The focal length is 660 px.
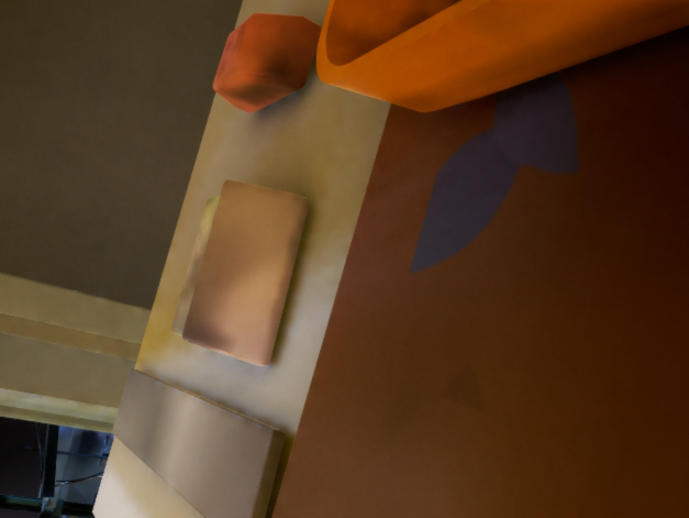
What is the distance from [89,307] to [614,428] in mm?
288

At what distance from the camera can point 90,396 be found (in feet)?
1.403

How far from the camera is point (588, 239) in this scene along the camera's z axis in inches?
3.44

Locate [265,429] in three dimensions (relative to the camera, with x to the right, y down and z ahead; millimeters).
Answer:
(-20, 43, 167)

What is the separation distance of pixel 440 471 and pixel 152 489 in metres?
0.175

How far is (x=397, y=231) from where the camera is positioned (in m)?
0.128

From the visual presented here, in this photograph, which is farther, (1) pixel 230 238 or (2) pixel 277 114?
(2) pixel 277 114

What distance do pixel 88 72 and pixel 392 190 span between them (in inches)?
9.69

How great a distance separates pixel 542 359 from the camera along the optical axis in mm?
88

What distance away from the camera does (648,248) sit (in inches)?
3.11

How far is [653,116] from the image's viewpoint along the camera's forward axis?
0.276 feet

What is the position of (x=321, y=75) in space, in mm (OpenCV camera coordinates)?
(-4, -33, 117)

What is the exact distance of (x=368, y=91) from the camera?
0.113m

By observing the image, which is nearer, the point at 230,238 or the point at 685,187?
the point at 685,187

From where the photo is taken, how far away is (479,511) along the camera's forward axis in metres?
0.090

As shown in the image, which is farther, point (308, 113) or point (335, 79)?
point (308, 113)

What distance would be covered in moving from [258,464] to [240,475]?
0.035ft
